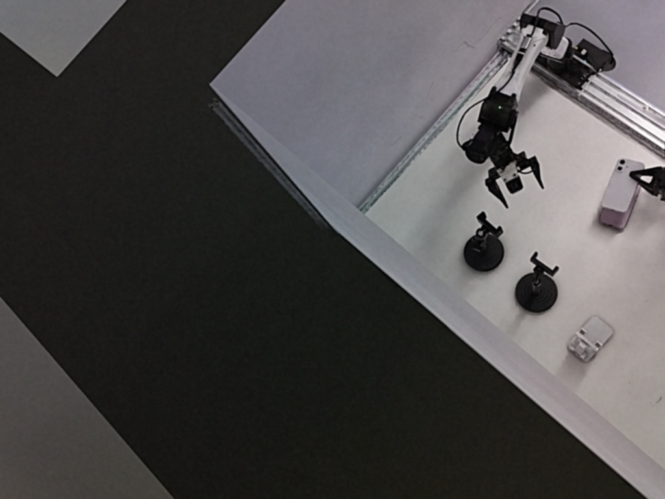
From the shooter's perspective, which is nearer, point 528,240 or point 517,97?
point 517,97

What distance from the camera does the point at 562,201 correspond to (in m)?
2.09

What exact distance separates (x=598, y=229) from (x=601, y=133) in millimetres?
286

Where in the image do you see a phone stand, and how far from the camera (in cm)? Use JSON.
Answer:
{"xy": [597, 331], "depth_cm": 196.7}

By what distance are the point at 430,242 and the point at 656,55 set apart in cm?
84.4

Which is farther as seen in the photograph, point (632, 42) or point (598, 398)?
point (632, 42)

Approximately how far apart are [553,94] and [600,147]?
21.4cm

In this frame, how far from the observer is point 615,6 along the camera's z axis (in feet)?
7.20

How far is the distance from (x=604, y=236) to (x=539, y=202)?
199mm

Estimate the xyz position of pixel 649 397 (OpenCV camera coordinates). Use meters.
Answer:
(0.820, 0.383, 1.903)

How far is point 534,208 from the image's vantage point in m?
2.11

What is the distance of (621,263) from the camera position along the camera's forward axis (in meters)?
2.01

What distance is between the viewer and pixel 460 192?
2.17m

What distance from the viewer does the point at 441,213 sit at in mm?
2172

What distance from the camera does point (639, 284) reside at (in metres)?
1.98

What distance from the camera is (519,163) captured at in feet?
5.93

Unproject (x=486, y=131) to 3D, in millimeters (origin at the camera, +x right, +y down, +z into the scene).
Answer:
(370, -282, 1761)

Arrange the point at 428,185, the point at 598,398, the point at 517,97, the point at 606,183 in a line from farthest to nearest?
1. the point at 428,185
2. the point at 606,183
3. the point at 598,398
4. the point at 517,97
